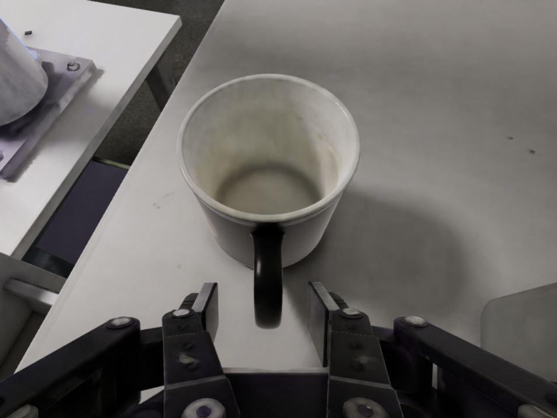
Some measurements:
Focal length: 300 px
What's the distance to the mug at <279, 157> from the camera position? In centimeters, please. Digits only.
23.1
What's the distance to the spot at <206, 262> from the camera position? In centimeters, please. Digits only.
21.3
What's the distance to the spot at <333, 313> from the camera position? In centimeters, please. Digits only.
10.6
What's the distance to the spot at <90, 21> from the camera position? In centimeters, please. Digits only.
57.7
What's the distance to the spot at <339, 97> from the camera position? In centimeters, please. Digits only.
28.7
